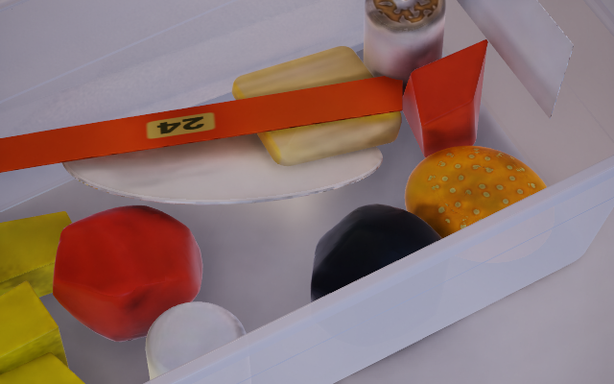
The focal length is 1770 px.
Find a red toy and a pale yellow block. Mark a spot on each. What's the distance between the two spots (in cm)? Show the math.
Red toy: pixel (449, 122), depth ≈ 80.9 cm
Pale yellow block: pixel (318, 139), depth ≈ 80.6 cm
Gap across the image ≈ 6.1 cm
Depth gap = 80.9 - 80.6 = 0.3 cm
Distance = sqrt(gap across the image^2 + depth gap^2) = sqrt(6.1^2 + 0.3^2) = 6.1 cm
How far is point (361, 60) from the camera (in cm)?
85.4
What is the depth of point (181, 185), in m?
0.78
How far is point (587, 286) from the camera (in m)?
0.80
